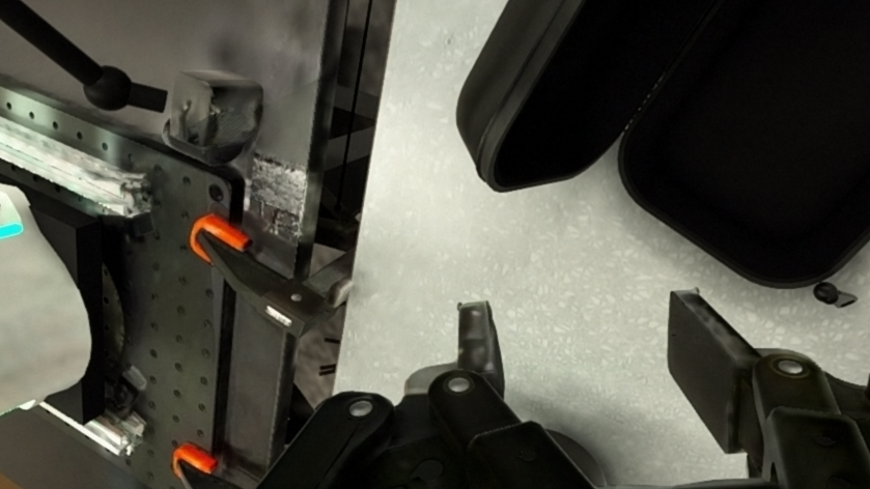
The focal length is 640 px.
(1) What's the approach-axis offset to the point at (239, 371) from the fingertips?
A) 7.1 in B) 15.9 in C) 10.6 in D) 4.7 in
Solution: C
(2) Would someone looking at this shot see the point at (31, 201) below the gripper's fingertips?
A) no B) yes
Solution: A
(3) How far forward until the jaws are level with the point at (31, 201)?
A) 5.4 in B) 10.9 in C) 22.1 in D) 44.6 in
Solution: B
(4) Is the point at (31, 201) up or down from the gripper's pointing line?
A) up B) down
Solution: B
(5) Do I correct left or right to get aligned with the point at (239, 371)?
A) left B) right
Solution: A
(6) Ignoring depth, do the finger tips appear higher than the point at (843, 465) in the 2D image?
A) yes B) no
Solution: A
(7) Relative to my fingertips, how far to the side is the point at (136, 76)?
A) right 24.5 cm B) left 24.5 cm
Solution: B
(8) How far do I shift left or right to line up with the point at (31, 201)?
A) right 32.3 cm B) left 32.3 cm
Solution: B
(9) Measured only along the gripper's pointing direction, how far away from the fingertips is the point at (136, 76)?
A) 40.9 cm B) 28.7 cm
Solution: B
